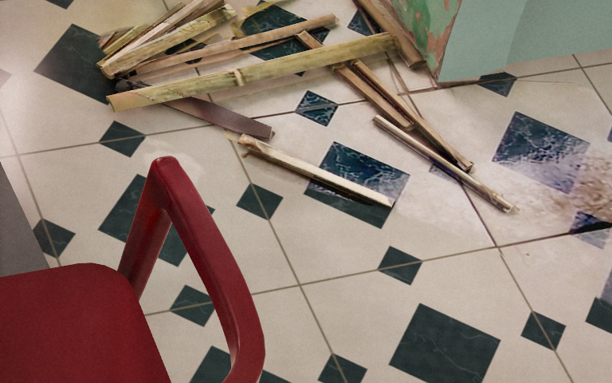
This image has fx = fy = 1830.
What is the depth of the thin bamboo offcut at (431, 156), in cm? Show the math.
Real size: about 24.5 cm
Opposite edges: (373, 118), (512, 209)
Size in pixels = sqrt((512 - 373)^2 + (209 - 118)^2) = 166 px
Depth = focal length * real size / size in pixels = 1830 * 24.5 / 166 = 270.1 cm
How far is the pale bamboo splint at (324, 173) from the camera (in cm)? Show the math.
Real size: about 23.6 cm
Opposite edges: (239, 138), (393, 202)
Size in pixels = sqrt((393 - 239)^2 + (202 - 138)^2) = 167 px
Depth = focal length * real size / size in pixels = 1830 * 23.6 / 167 = 258.6 cm
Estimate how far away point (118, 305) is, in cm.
201.7
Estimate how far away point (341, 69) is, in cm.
272.9
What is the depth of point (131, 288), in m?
2.036
